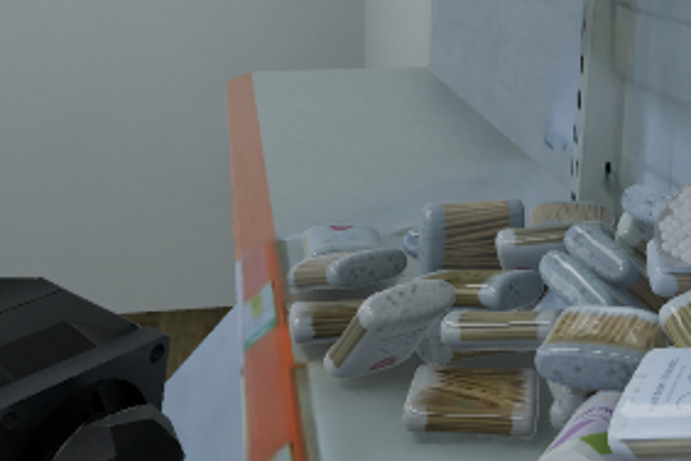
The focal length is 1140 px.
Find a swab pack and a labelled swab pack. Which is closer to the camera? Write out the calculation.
Swab pack: at (381, 339), depth ~ 68.6 cm
Labelled swab pack: at (660, 415), depth ~ 52.5 cm
Depths: 52.5 < 68.6
Answer: labelled swab pack
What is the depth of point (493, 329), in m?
0.67
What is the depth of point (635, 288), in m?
0.70
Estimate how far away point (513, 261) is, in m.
0.77
